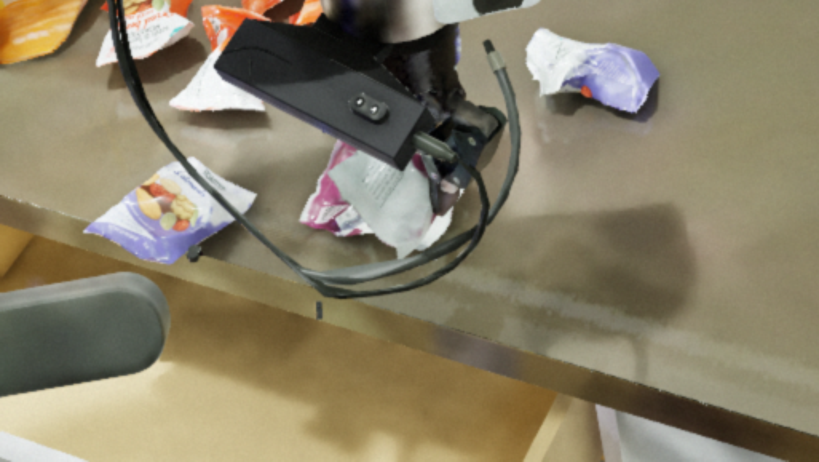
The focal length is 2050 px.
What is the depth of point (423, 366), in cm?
157.7
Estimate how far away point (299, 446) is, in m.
1.54
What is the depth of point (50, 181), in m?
1.52
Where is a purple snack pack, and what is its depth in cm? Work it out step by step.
Position in the image: (551, 58)
Endpoints: (527, 58), (652, 85)
Apparent span = √((652 − 527)² + (85 − 58)²) = 128 px
True span ≈ 9.5 cm
Depth = focal length × true span / apparent span = 2050 × 9.5 / 128 = 152.1 cm
